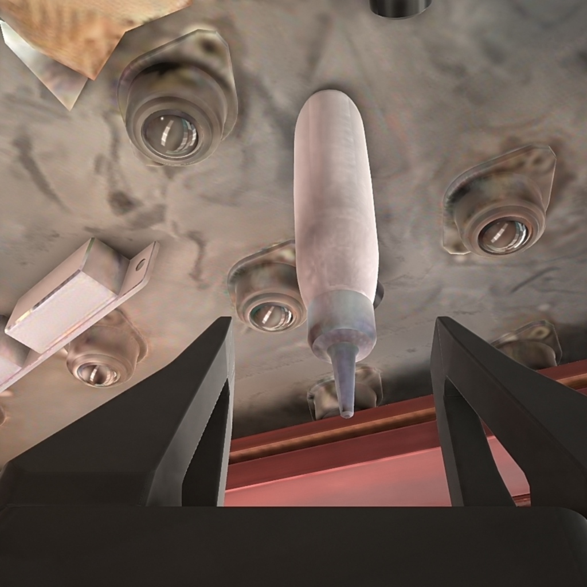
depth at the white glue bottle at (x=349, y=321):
15.0 centimeters
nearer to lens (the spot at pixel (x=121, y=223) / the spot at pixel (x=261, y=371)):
the spot at pixel (x=121, y=223)
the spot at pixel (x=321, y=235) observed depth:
15.5 centimeters
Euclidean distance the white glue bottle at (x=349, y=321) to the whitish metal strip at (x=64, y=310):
11.8 centimeters
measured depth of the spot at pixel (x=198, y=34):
17.3 centimeters
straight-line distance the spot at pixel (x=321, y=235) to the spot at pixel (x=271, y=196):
6.4 centimeters
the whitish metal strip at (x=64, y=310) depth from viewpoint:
23.1 centimeters
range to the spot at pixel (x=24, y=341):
24.3 centimeters
